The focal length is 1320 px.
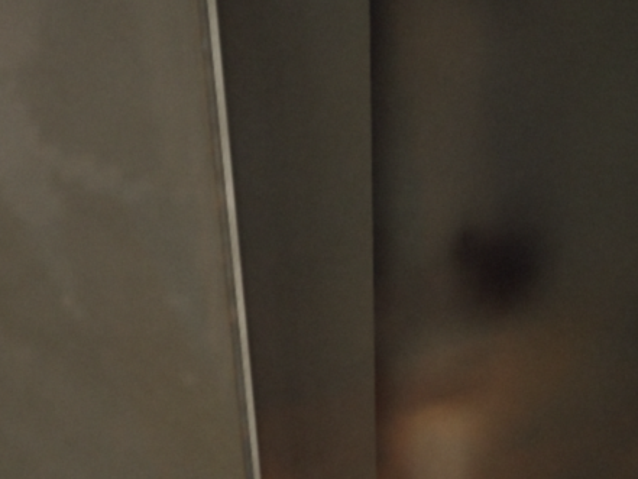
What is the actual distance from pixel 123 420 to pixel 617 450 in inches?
17.72

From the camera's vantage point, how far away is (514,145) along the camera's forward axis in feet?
3.139

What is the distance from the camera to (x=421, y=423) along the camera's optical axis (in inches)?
43.06

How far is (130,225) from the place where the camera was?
0.990 metres

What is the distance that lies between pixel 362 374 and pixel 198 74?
11.56 inches

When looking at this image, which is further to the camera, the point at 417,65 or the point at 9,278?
the point at 9,278

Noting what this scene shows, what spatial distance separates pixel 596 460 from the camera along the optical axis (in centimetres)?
121.1

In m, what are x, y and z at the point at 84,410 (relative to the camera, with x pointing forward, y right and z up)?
(1.179, -0.212, -0.154)

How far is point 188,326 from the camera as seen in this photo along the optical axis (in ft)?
3.342

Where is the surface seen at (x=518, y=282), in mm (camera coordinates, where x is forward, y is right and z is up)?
(1040, 157, -34)

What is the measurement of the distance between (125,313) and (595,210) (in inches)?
14.95

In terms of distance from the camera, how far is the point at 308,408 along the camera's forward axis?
1029 mm

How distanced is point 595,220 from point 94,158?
387 millimetres

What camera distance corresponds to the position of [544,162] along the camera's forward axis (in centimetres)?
97.7

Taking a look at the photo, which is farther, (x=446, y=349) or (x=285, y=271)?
(x=446, y=349)

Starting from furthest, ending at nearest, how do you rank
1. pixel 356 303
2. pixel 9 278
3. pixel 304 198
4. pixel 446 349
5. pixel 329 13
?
pixel 9 278, pixel 446 349, pixel 356 303, pixel 304 198, pixel 329 13

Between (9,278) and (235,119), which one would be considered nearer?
(235,119)

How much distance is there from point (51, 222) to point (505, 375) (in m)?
0.393

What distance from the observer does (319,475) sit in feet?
3.537

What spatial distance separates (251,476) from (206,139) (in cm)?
33.5

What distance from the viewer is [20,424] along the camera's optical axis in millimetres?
1264

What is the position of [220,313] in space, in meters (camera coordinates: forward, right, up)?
(0.987, -0.074, -0.055)

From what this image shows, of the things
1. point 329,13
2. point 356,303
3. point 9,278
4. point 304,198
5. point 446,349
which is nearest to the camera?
point 329,13
